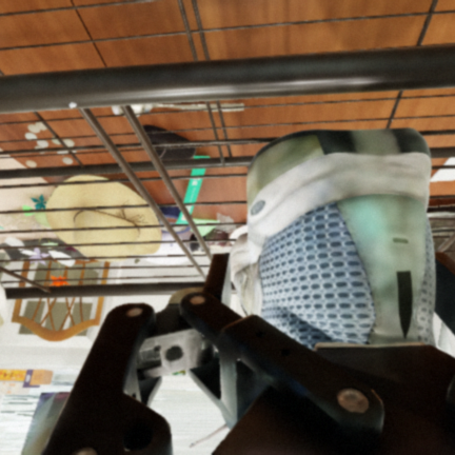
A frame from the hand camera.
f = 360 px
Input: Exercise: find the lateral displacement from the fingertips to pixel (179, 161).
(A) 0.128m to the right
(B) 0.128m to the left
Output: (B)
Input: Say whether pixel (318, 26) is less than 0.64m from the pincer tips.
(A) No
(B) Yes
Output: (B)
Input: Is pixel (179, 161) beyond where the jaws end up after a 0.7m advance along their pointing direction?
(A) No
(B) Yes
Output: (A)
